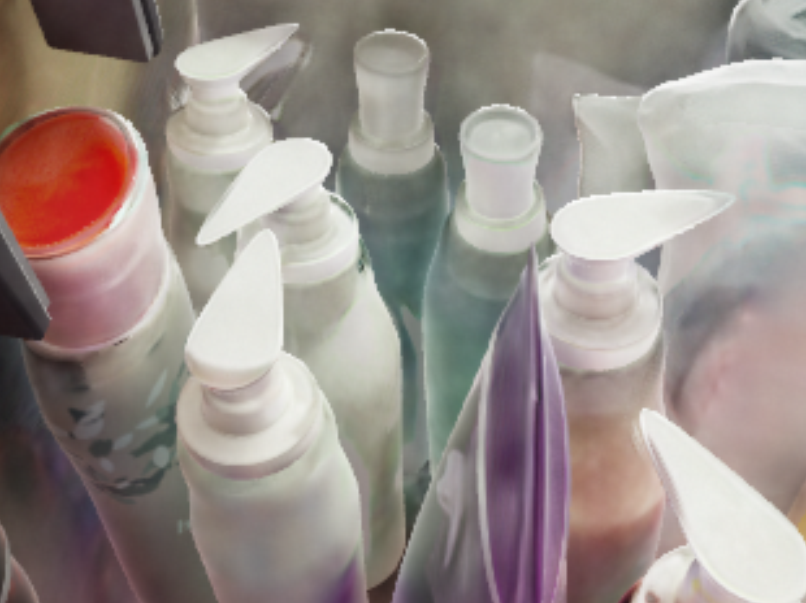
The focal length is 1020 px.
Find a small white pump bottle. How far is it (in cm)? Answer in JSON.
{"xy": [276, 565], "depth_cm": 22.5}
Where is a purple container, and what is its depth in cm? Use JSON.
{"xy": [466, 565], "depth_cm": 18.5}
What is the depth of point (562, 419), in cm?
18.9
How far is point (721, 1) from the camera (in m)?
0.265
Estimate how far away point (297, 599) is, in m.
0.239
